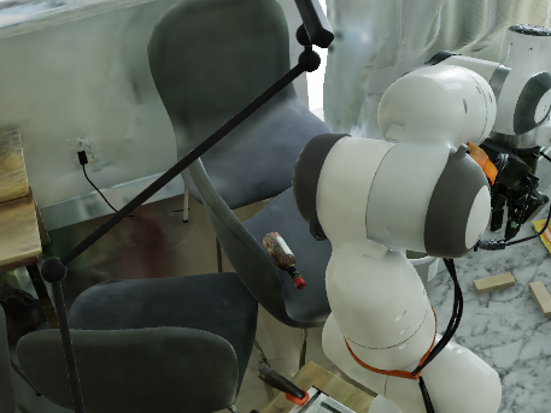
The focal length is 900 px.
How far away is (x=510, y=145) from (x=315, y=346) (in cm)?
136.6

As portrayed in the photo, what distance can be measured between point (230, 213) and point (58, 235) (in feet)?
4.321

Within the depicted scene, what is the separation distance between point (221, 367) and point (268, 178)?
827 millimetres

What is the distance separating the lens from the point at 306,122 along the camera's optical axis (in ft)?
8.712

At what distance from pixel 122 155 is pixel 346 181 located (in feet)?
6.939

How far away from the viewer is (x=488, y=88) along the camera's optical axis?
1074 millimetres

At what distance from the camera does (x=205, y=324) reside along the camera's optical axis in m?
2.136

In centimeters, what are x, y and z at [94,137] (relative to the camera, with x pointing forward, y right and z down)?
(290.5, -58.7, -22.3)

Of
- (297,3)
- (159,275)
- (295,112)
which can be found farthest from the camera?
(159,275)

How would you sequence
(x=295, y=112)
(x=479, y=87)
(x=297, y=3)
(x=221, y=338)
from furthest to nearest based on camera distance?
1. (x=295, y=112)
2. (x=221, y=338)
3. (x=297, y=3)
4. (x=479, y=87)

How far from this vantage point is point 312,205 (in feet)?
3.239

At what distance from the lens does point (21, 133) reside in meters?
2.807

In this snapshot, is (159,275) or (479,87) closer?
(479,87)

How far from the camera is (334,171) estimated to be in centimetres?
96.8

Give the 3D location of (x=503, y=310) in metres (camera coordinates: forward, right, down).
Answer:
(1.721, 0.430, 0.196)

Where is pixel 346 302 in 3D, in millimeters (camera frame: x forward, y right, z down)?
(976, 76, 104)

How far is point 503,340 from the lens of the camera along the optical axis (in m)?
1.671

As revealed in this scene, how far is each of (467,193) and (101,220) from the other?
232.0 centimetres

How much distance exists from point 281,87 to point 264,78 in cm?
127.5

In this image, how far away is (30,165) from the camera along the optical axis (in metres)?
2.897

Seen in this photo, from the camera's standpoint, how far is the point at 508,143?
1.379 m
